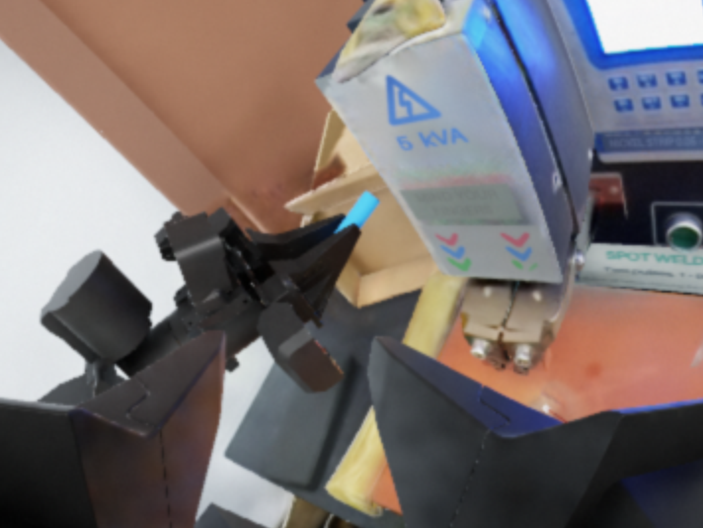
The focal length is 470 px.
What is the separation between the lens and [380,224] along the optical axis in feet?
1.871

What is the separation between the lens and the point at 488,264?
226 mm

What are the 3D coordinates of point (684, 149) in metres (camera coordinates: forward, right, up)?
(0.242, 0.215, 0.074)

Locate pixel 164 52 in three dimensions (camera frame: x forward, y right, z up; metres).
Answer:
(0.717, -0.311, 0.381)

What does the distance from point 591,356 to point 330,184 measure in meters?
0.318

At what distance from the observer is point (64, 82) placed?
0.579 meters

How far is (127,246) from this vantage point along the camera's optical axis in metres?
0.689

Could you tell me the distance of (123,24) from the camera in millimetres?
654

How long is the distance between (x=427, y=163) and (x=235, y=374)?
75.8 centimetres

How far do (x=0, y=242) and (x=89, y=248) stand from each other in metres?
0.144

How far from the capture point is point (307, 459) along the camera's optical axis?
1.625 feet

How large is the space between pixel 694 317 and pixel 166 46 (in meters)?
0.830

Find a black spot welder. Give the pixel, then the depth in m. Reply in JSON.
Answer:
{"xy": [540, 125], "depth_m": 0.188}

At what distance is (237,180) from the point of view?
0.844 meters

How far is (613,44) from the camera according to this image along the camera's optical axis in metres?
0.218

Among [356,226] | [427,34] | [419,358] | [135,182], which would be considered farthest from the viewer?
[135,182]

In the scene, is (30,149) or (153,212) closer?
(30,149)

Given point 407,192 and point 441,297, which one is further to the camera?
point 441,297
